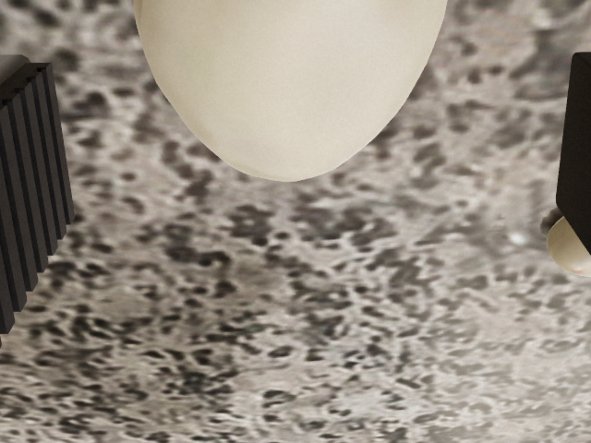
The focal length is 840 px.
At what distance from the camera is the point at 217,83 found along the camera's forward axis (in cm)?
11.7

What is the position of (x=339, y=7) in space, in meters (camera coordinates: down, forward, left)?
(-0.027, 0.107, -0.006)

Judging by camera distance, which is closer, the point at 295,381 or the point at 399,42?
the point at 399,42

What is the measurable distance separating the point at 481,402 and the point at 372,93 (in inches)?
6.34

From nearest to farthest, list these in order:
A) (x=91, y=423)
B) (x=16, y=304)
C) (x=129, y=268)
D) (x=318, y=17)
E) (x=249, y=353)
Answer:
(x=16, y=304) → (x=318, y=17) → (x=129, y=268) → (x=249, y=353) → (x=91, y=423)

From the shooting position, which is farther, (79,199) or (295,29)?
(79,199)

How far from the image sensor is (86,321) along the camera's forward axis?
21.4 centimetres

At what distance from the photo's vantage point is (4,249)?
0.276 feet

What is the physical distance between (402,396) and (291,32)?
0.164 meters

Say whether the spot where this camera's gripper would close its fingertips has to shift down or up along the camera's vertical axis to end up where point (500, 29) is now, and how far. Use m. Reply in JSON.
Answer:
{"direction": "up", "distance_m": 0.019}

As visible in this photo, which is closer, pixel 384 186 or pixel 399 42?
pixel 399 42

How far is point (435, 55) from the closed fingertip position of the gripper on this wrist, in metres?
0.043

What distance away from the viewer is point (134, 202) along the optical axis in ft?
0.577

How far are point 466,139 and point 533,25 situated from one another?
0.094 feet

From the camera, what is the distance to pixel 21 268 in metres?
0.090

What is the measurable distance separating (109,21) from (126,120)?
23 mm

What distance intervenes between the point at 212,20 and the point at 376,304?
0.115 metres

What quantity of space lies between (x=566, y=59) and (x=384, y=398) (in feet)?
0.444

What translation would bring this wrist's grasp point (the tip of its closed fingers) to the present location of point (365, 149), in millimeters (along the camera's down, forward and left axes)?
(0, 53, -11)

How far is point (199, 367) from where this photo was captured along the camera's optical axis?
9.23 inches

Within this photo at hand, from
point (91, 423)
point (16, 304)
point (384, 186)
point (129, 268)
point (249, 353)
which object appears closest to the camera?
point (16, 304)

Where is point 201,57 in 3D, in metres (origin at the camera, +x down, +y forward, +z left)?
(-0.022, 0.114, 0.013)

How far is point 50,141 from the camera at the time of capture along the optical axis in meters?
0.099

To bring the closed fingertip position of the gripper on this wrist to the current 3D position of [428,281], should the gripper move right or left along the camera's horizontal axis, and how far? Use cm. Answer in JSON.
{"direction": "right", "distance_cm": 3.0}

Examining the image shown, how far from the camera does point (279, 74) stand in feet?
0.380

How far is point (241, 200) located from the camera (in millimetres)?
176

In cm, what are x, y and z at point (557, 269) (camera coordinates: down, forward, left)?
(1.1, 19.7, -6.2)
